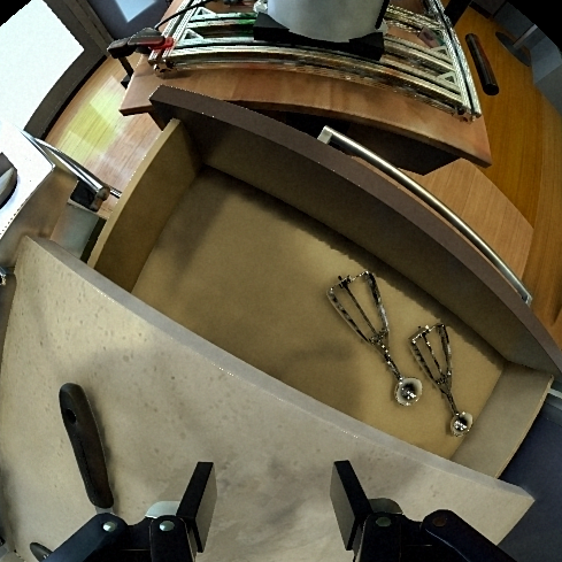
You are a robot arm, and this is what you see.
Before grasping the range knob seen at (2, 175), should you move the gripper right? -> no
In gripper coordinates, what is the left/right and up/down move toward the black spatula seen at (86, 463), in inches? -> It's 5.7in to the left and 1.8in down.
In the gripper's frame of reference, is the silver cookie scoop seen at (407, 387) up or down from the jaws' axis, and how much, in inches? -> Move the gripper 2.0in down.
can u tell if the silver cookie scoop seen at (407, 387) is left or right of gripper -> Going by the photo, right.
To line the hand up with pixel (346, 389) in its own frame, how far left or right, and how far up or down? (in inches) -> Aligning the claw with pixel (346, 389) in gripper coordinates takes 4.2in to the right and 1.9in down.
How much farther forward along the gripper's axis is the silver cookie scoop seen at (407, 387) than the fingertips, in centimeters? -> About 23.7cm, forward only.
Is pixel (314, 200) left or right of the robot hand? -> Right.
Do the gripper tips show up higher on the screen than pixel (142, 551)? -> Yes.
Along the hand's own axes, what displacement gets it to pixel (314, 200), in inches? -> You'd move 1.9in to the right, 7.4in up and 7.4in forward.
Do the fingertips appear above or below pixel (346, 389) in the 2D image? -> In the 2D image, the fingertips are below pixel (346, 389).
